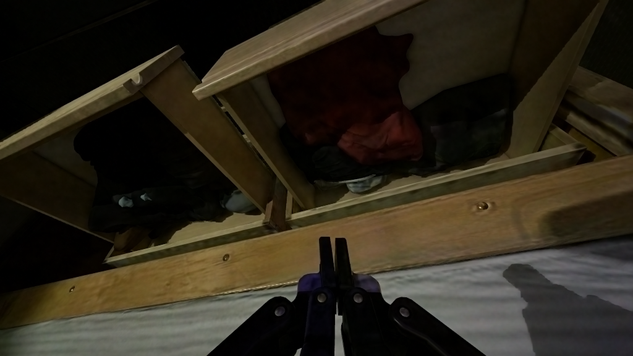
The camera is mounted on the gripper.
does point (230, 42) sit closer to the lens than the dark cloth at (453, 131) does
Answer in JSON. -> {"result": false}
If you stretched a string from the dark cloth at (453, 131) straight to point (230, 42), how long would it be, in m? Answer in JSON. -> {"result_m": 0.939}
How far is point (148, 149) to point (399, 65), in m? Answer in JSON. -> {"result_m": 0.664}
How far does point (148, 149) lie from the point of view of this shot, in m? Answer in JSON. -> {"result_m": 0.581}
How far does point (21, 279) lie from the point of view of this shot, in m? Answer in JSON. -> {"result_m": 1.013}
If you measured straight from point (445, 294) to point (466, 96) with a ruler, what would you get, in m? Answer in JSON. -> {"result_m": 0.447}
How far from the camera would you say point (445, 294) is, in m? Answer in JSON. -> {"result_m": 0.305}
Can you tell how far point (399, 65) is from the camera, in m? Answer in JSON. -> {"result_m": 0.451}
